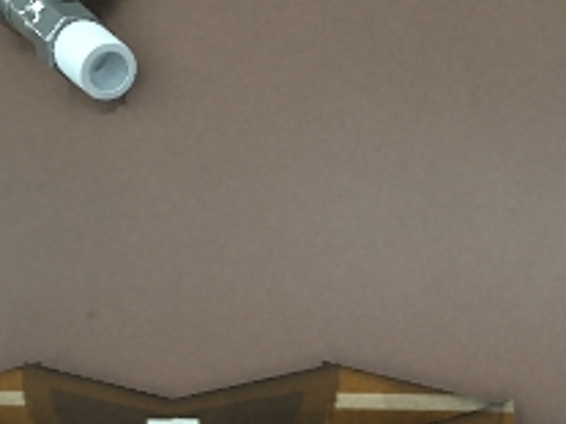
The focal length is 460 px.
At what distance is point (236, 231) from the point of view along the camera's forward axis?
256 millimetres

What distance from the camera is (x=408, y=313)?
0.703 ft

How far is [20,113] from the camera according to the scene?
317mm

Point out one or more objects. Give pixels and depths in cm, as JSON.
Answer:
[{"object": "pipe fitting", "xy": [56, 17], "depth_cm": 27.5}]

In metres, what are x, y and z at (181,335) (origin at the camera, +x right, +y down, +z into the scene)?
(-0.048, 0.070, 0.252)

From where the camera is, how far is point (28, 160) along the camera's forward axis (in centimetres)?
30.8

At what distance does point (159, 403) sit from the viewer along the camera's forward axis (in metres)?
0.241

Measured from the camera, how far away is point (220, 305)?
24.9 cm

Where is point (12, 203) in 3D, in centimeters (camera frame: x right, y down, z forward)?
(-14.0, 0.6, 30.5)

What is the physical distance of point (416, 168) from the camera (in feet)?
0.760

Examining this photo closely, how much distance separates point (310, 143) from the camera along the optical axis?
0.833 ft
